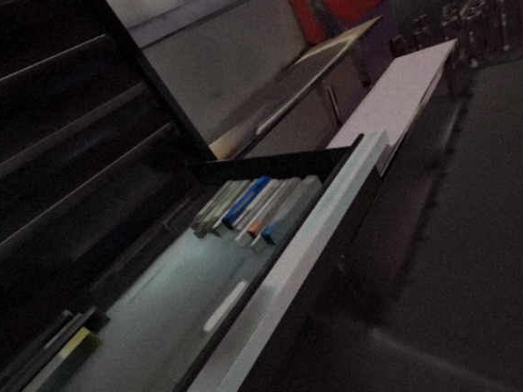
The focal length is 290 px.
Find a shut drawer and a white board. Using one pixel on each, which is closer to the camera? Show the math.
Shut drawer: pixel (89, 220), depth: about 44.2 cm
White board: pixel (399, 88), depth: about 124.1 cm
Depths: 44.2 < 124.1
Closer to the camera: shut drawer
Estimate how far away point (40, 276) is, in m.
0.402
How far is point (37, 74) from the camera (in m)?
0.391
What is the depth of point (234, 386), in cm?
17.1
